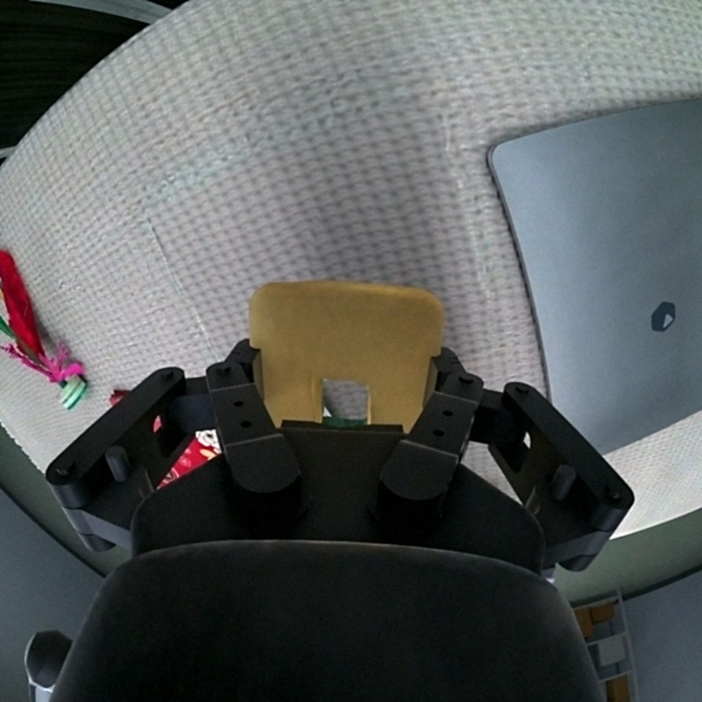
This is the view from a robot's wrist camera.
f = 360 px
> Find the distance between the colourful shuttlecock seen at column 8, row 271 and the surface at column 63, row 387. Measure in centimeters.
Around 14.7 centimetres, point to point.
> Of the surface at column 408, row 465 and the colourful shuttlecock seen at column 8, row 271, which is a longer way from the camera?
The colourful shuttlecock seen at column 8, row 271 is further away.
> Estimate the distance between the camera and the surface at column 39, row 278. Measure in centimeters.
The depth is 26.8 centimetres.
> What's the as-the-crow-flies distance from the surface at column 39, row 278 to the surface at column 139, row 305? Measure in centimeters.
Just about 14.4 centimetres.
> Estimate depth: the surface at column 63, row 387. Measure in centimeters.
31.5 centimetres.
